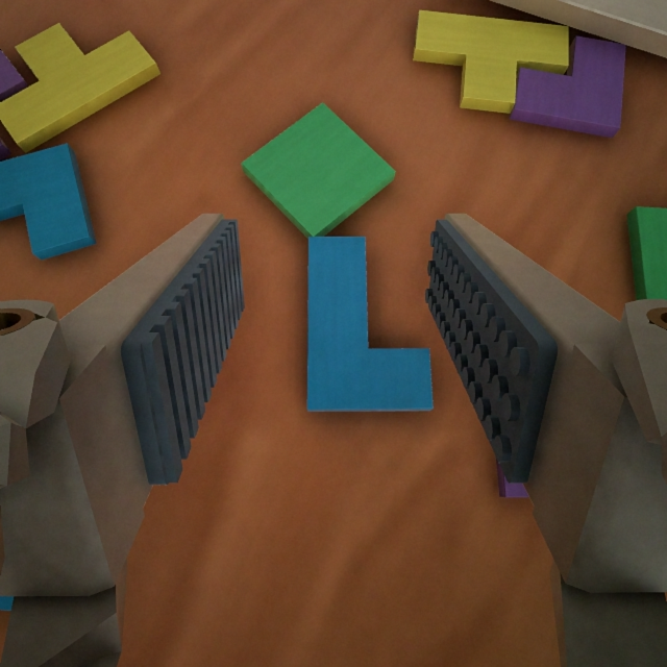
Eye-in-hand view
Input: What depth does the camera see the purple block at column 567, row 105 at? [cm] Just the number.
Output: 14.0
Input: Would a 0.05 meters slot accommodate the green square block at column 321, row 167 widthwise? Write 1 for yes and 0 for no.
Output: 1
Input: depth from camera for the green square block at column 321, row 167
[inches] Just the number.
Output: 5.3
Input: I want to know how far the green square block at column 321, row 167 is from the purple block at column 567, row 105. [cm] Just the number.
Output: 7.2
